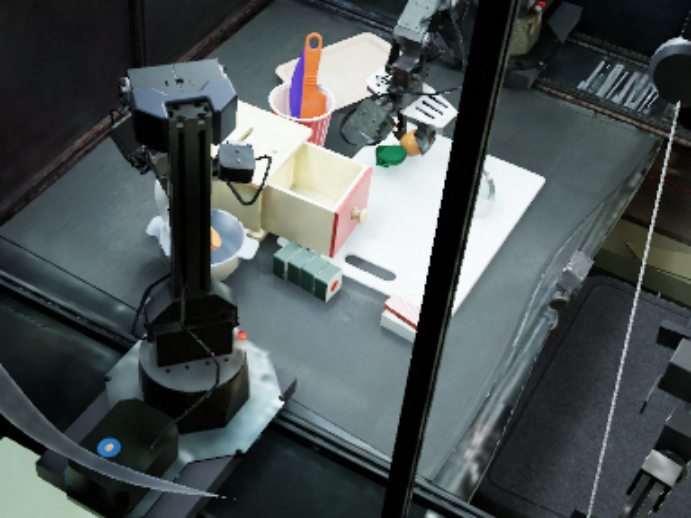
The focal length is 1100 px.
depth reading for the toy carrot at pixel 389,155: 5.5 ft.
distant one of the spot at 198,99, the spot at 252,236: The spot at 252,236.
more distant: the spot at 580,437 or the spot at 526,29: The spot at 526,29.
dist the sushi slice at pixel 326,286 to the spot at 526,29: 2.2 ft.
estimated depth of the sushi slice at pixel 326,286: 4.9 ft.
